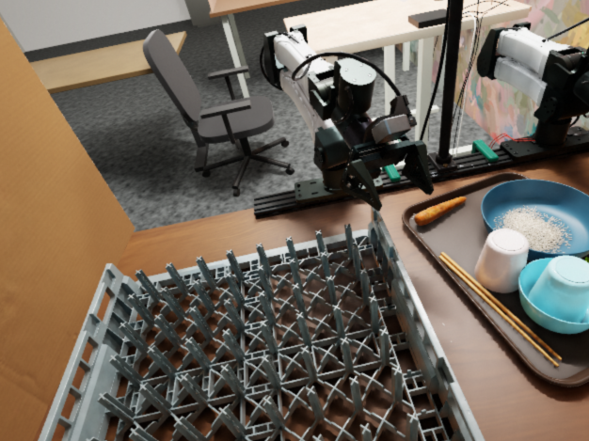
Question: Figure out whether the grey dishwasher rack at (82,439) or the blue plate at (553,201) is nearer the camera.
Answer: grey dishwasher rack

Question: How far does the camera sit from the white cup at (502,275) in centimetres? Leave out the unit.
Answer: 54.6

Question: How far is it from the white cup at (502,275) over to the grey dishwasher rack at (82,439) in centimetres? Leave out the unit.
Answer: 63.9

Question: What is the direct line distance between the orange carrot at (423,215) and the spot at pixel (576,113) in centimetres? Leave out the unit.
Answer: 38.6

